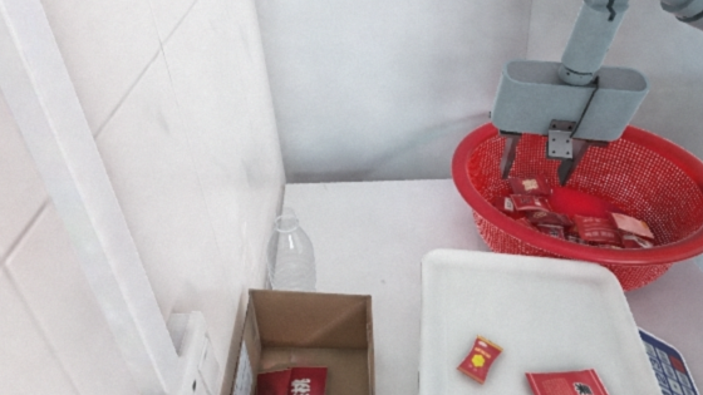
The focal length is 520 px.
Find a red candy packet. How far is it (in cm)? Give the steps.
Pixel: (529, 184)
Edge pixels: (509, 184), (548, 184)
Size in the image = 548 - 509 = 39 px
Real size ≈ 6.4 cm
Depth = focal length · real size / size in the image = 520 · 6.4 / 39 = 85.3 cm
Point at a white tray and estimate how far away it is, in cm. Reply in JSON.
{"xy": [588, 304], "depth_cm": 58.9}
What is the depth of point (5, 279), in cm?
24.3
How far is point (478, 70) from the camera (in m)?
0.885
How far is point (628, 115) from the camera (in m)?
0.623
